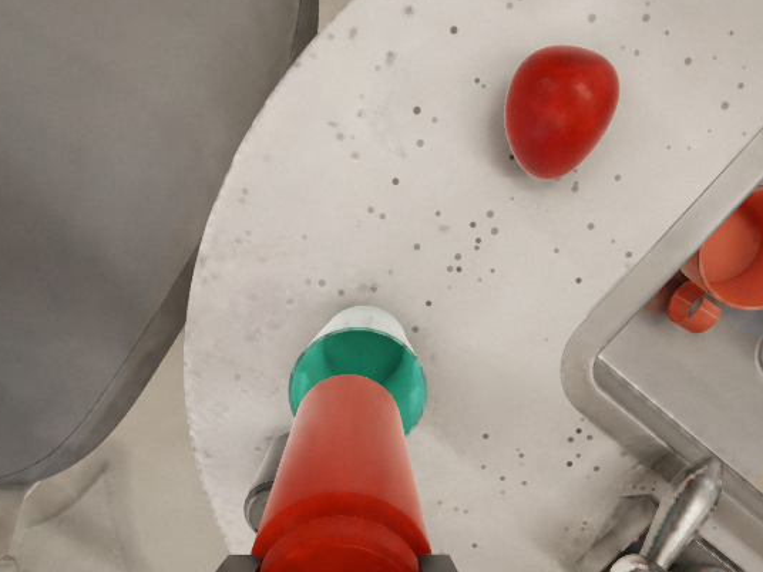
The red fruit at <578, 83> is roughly 38 mm across.
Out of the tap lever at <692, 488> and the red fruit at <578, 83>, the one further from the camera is the tap lever.
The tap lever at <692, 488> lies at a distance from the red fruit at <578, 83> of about 167 mm.
